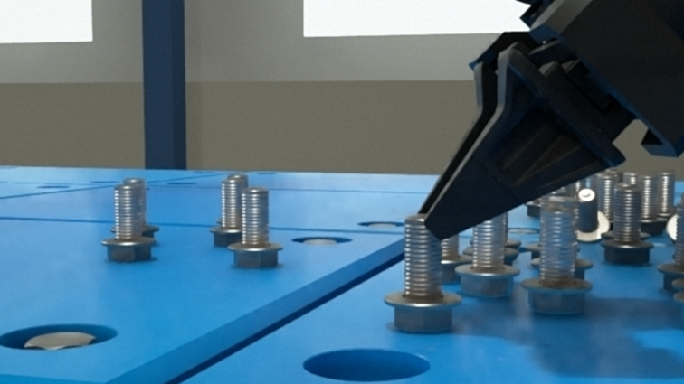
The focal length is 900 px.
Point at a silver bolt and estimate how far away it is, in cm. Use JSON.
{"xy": [421, 252], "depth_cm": 37.0}
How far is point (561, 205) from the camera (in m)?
0.474
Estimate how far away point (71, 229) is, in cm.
72.1
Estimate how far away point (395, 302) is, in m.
0.369
